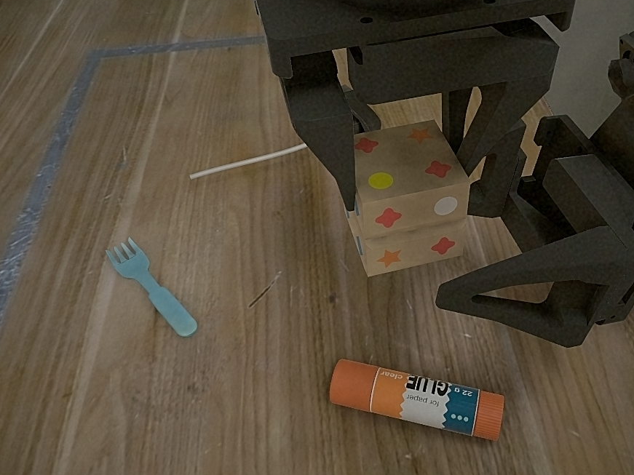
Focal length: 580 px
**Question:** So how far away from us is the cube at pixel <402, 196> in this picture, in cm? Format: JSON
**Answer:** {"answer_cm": 24.0}

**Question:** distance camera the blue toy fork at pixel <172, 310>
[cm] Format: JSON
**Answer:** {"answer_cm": 42.5}

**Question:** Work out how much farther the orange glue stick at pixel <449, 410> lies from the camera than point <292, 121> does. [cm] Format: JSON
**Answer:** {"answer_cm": 13.3}

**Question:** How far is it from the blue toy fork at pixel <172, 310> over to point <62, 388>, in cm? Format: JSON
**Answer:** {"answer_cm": 8.4}

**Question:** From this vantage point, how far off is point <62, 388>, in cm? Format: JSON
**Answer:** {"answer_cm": 39.6}

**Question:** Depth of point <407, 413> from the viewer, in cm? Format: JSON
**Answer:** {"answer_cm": 33.8}

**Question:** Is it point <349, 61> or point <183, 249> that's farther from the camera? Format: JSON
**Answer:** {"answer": "point <183, 249>"}

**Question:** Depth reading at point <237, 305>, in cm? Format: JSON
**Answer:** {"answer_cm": 42.8}

